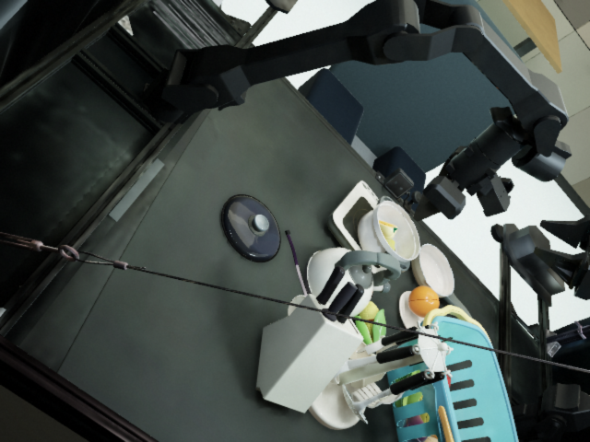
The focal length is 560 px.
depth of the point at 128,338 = 66.1cm
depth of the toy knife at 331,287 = 73.4cm
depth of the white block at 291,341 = 73.4cm
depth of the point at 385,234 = 99.4cm
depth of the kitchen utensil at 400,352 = 72.4cm
